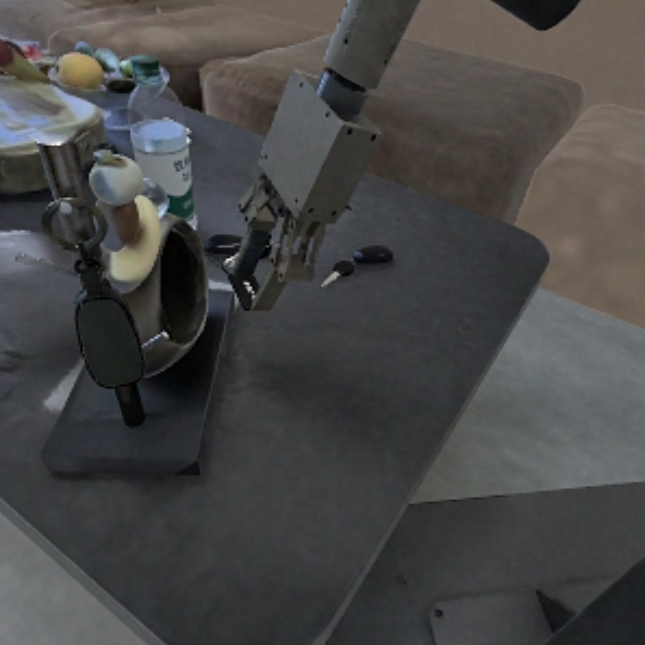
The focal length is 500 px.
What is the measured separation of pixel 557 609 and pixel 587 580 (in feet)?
0.29

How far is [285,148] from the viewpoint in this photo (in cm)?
40.0

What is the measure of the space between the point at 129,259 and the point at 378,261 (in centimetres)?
37.8

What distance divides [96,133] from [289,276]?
24.25 inches

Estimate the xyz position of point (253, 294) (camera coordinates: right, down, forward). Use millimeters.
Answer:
(-67, -26, 487)

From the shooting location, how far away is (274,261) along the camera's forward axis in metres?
0.43

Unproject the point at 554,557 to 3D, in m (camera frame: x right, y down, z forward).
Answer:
(0.275, 0.279, 0.574)

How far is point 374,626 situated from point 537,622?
6.79 inches

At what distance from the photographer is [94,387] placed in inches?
18.80

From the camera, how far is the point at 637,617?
0.31 meters

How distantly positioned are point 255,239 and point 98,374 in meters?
0.18

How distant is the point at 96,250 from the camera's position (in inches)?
13.11

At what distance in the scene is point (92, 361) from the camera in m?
0.36

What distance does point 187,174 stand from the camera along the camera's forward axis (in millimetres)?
667

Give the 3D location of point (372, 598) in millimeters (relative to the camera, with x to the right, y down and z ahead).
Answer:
(54, 298, 528)

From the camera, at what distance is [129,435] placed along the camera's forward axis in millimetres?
440

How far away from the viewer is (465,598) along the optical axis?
524 mm
